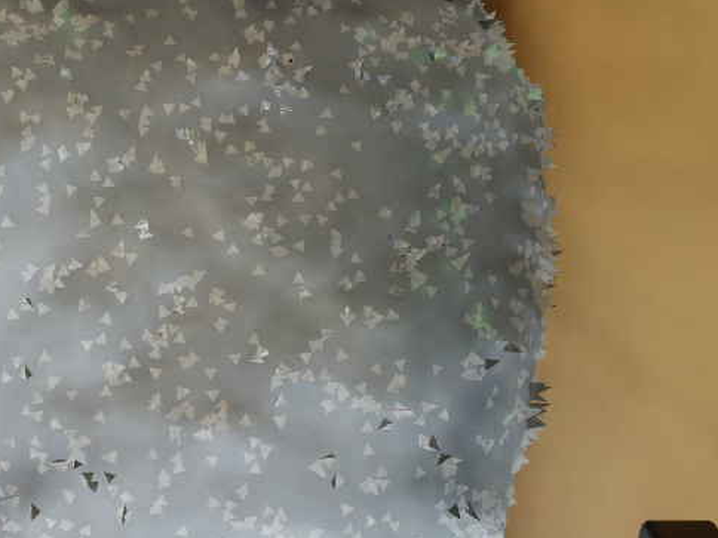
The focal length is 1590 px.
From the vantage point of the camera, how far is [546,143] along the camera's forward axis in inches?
7.73

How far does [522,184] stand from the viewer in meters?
0.18

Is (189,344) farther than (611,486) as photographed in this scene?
No

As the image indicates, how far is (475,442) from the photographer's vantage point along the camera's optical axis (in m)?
0.17

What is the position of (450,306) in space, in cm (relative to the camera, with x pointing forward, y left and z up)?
(16.5, -0.9, -0.4)

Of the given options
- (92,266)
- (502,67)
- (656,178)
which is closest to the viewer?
(92,266)

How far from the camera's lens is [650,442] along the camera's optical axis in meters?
0.23

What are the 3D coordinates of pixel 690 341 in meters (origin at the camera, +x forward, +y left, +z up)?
(0.230, -0.047, -0.010)

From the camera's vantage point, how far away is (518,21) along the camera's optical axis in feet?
0.70

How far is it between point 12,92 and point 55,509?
0.140ft

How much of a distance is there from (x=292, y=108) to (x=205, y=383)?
0.100 feet

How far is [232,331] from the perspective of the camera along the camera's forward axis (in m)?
0.16

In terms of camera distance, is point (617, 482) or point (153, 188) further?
point (617, 482)

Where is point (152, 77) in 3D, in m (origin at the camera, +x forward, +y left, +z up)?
(0.165, 0.022, 0.020)

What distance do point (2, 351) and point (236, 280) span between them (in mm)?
25

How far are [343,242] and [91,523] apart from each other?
3.8 centimetres

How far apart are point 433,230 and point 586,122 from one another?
5.9 centimetres

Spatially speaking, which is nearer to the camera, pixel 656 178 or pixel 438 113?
pixel 438 113

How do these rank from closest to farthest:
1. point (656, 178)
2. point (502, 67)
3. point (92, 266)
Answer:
point (92, 266) < point (502, 67) < point (656, 178)

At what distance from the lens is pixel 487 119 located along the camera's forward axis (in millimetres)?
175

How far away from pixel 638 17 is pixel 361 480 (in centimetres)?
8.7

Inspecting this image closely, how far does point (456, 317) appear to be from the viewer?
0.17 meters

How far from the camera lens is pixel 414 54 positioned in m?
0.17
